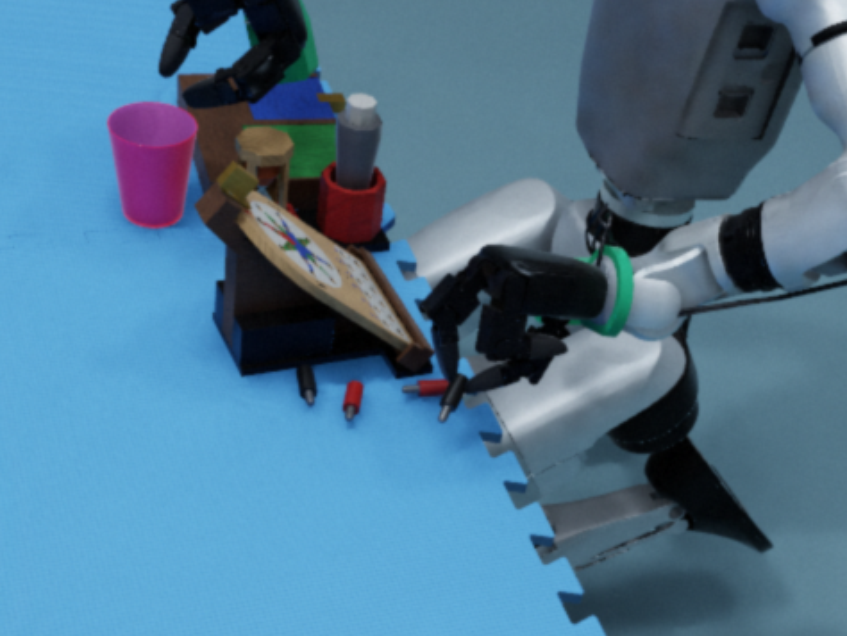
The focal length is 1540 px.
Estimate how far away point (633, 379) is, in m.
1.301
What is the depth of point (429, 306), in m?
1.120
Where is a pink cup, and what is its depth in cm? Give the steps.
Pixel: (161, 140)
Edge pixels: (152, 102), (152, 228)
Size in the image = 228 - 102 = 126 px
Real size ≈ 10.6 cm
Distance = focal length * real size / size in the image = 1540 * 10.6 / 126 = 129.6 cm
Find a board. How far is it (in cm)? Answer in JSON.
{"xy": [286, 233], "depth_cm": 117.4}
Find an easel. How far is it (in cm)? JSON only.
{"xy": [268, 317], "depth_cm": 118.2}
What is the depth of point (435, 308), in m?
1.115
